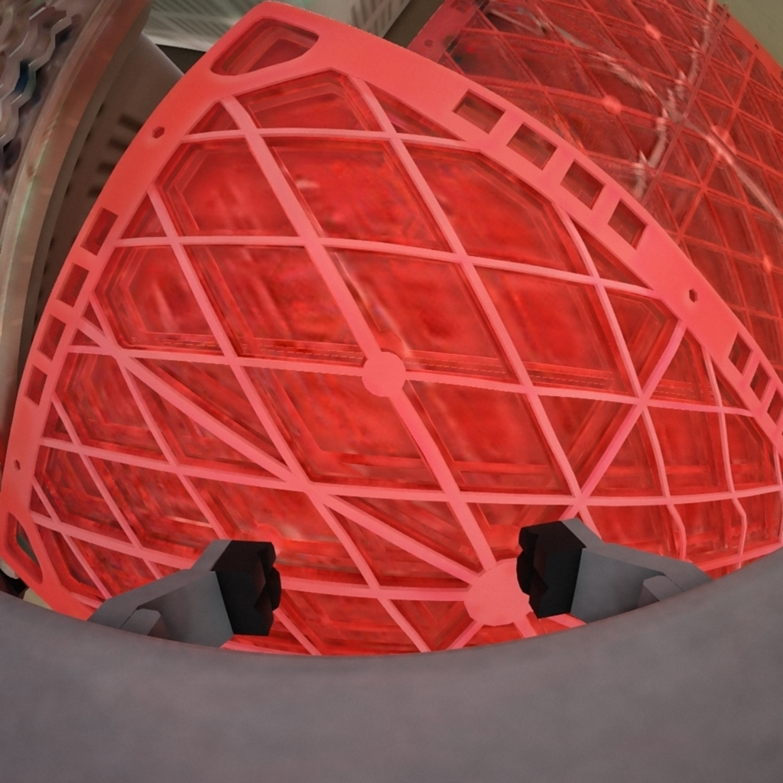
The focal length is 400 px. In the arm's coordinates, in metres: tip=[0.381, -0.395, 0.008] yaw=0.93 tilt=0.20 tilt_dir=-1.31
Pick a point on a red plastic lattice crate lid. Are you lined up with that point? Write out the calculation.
Red plastic lattice crate lid: at (336, 51)
Spot straight below the gripper: (408, 467)
Gap right in the picture ≈ -0.019 m
Gap up in the picture ≈ 0.151 m
Picture right, in the arm's axes = (cos(yaw), sin(yaw)) = (cos(0.93), sin(0.93)) = (0.598, 0.802)
Picture up, in the arm's axes = (-sin(yaw), cos(yaw)) = (-0.802, 0.598)
Move = gap right * picture right + gap up * picture up = -0.019 * (0.598, 0.802) + 0.151 * (-0.802, 0.598) = (-0.132, 0.075) m
Goal = tip + move = (0.381, -0.395) + (-0.132, 0.075) = (0.249, -0.320) m
Length of the move = sqrt((-0.132)^2 + 0.075^2) = 0.152 m
Lined up (within 0.02 m)? 0.152 >= 0.02, so no
